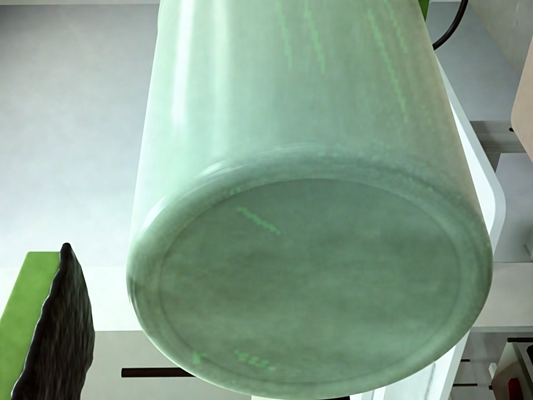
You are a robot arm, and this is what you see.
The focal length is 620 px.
Is the arm lined up on the spot at pixel x=353, y=29, give or take 2 centimetres? Return JSON.
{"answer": false}
Is the arm lined up on the spot at pixel x=405, y=2, give or take 1.5 centimetres? Return JSON.
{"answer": false}
Is the arm lined up on the spot at pixel x=290, y=56, give or take 2 centimetres? Return JSON.
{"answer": false}
